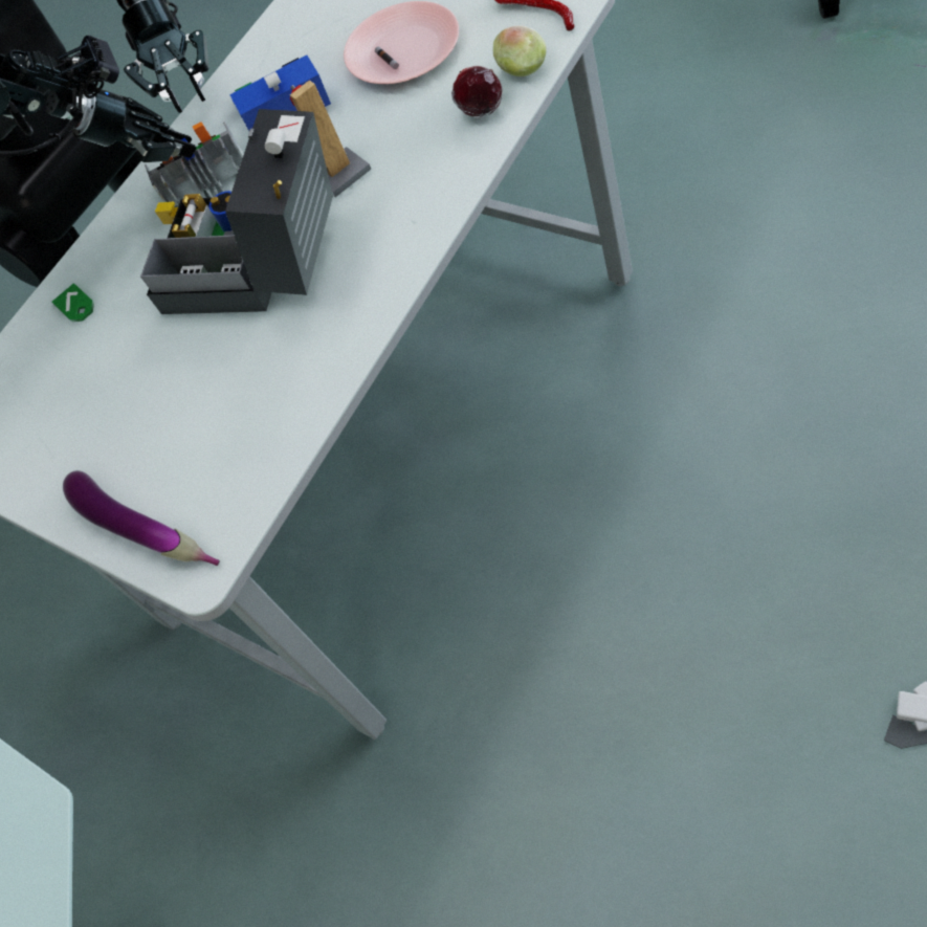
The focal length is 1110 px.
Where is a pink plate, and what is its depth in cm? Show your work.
Location: (425, 46)
Endpoints: (344, 61), (458, 23)
Apparent size = √((458 − 344)² + (61 − 23)²) = 120 px
Physical size ≈ 19.4 cm
Distance from the camera = focal length × physical size / apparent size = 1110 × 19.4 / 120 = 179.4 cm
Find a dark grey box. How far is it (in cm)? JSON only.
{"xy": [267, 225], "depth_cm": 141.0}
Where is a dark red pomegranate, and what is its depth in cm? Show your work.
Location: (467, 88)
Endpoints: (453, 83), (501, 99)
Apparent size = √((501 − 453)² + (99 − 83)²) = 51 px
Physical size ≈ 7.6 cm
Distance from the camera = focal length × physical size / apparent size = 1110 × 7.6 / 51 = 165.4 cm
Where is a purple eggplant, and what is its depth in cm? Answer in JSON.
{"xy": [115, 515], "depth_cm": 138.7}
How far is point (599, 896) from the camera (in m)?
1.72
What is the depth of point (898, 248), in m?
2.24
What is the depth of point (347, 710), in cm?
180.3
